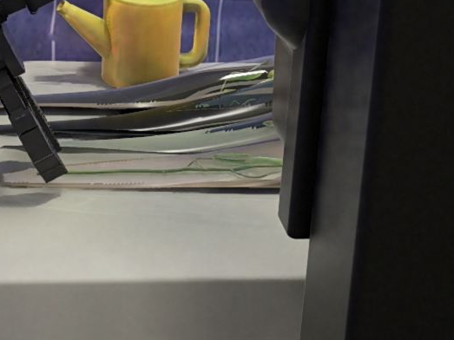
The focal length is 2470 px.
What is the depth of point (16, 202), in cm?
270.2
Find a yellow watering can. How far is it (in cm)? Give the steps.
Position in the image: (132, 47)
Edge pixels: (93, 48), (205, 3)
Apparent size = sqrt((205 - 93)**2 + (48 - 3)**2) = 121 px
True size ~ 15.0 cm
Distance = focal length * true size / apparent size = 2470 * 15.0 / 121 = 306.2 cm
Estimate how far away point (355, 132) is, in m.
2.211
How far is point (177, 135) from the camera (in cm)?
285.1
